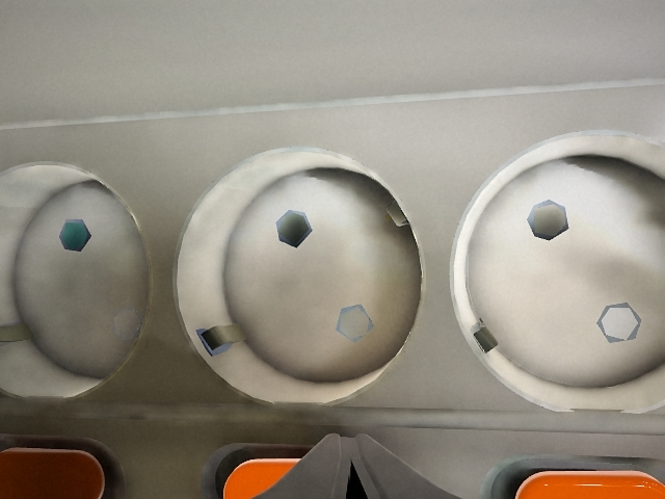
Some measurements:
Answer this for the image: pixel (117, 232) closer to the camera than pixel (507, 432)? No
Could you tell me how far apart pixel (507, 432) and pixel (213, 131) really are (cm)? 6.0
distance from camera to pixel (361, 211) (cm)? 12.8
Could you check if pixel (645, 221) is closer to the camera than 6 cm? No
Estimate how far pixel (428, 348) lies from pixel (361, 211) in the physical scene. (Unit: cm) 3.0
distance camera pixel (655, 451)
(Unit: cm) 10.1
